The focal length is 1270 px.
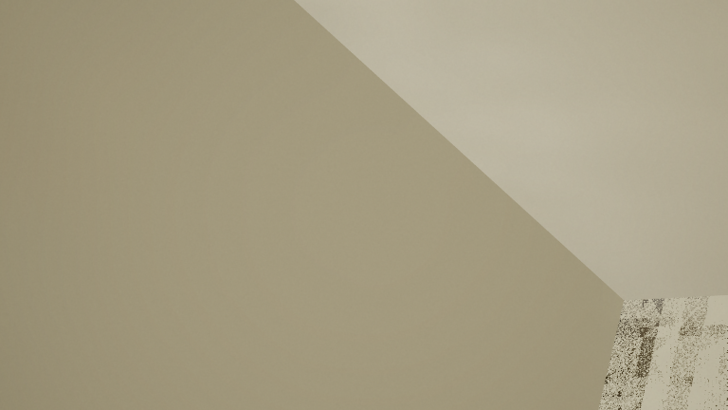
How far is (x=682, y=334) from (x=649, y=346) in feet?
0.211

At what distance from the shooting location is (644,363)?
2271 millimetres

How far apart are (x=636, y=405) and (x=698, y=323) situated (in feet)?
0.595

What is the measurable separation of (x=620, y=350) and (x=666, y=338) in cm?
9.4

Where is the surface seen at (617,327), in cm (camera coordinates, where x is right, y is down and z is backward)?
(46.9, 22.7, -235.2)

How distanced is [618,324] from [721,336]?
0.218m

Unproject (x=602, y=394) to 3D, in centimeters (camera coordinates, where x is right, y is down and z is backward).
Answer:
(43.0, 34.1, -229.5)

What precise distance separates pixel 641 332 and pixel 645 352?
0.044 m

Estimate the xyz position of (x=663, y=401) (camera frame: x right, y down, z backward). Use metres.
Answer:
(0.518, 0.341, -2.202)

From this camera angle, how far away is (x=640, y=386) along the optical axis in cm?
225.0

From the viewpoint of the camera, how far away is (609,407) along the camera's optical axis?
2270mm

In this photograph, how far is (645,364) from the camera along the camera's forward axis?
7.441 ft

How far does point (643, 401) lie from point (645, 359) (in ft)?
0.275

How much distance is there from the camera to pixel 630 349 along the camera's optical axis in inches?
90.80

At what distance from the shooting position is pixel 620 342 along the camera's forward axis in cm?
233.1

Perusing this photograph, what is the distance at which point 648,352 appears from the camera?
7.470ft

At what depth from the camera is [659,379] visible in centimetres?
223.2

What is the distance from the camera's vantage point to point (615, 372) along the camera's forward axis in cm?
230.2
